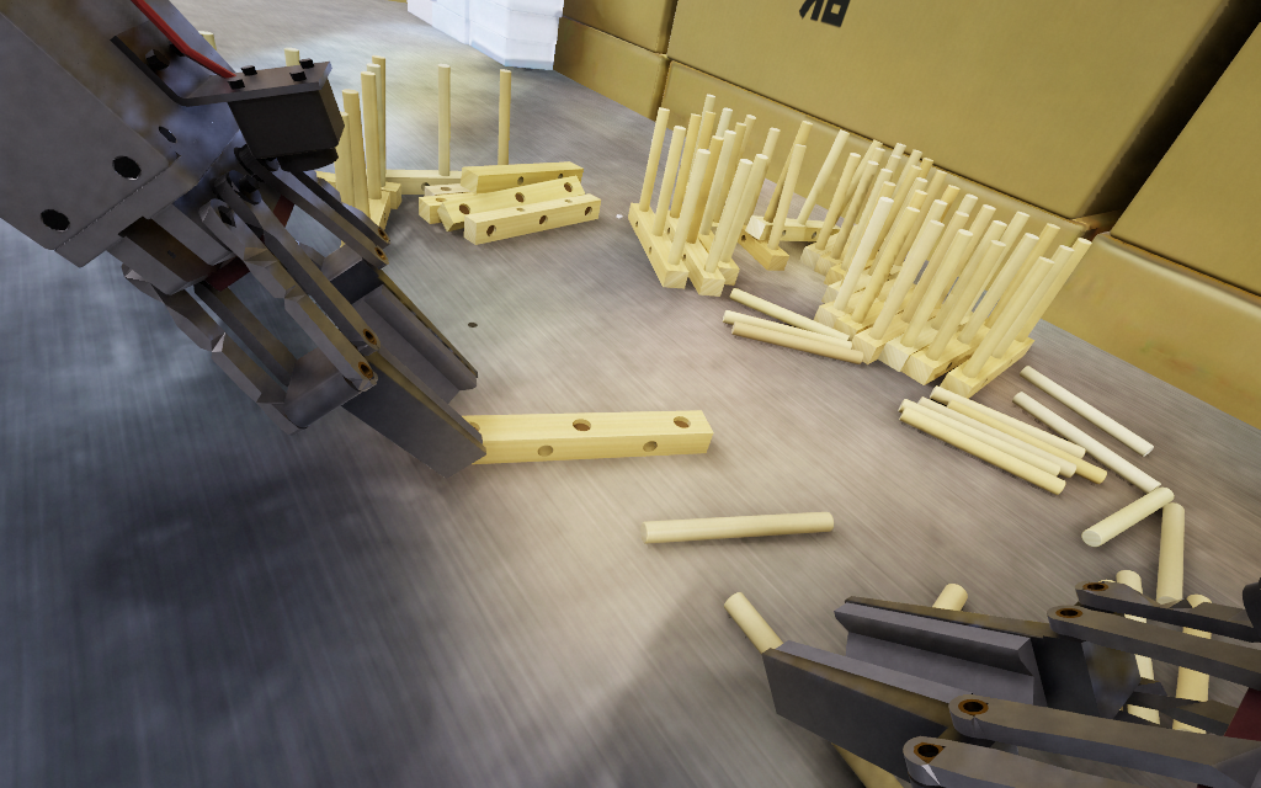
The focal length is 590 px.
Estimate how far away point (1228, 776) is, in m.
0.10
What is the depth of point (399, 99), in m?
0.73
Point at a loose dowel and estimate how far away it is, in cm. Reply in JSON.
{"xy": [1095, 478], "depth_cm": 35.5}
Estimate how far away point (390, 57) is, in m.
0.90
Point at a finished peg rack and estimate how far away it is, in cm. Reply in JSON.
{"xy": [656, 245], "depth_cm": 48.3}
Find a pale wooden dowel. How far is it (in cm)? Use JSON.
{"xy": [680, 530], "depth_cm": 25.6}
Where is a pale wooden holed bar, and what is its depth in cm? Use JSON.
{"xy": [565, 436], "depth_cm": 27.9}
